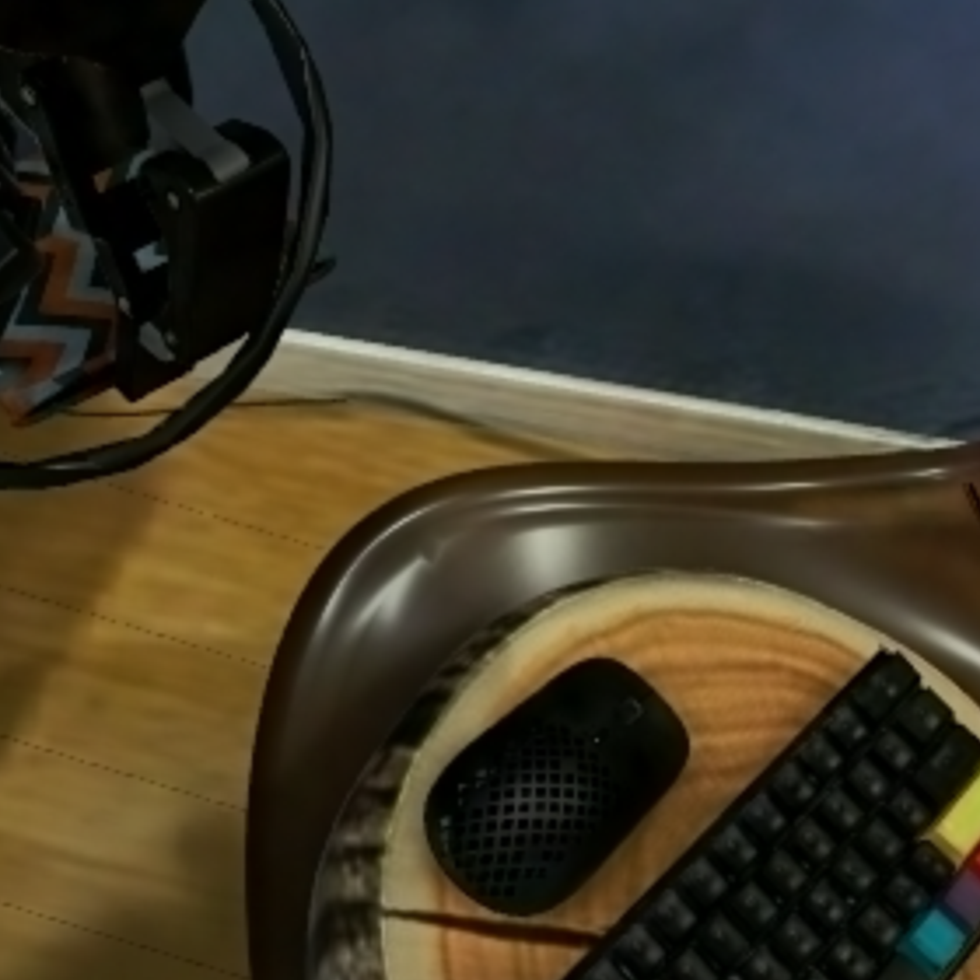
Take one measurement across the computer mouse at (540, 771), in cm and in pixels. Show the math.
Physical span: about 6.6 cm
Opposite edges: (493, 724), (619, 850)
Span in pixels = sqrt((619 - 493)^2 + (850 - 724)^2) = 178 px
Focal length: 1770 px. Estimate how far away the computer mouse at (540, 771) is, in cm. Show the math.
Distance from the camera = focal length * physical span / span in pixels = 1770 * 6.6 / 178 = 65.6 cm
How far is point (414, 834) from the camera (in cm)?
67.7
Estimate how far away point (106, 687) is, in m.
1.299
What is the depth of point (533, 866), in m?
0.655
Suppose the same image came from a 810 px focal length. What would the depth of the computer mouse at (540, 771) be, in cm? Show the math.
Distance from the camera = focal length * physical span / span in pixels = 810 * 6.6 / 178 = 30.0 cm
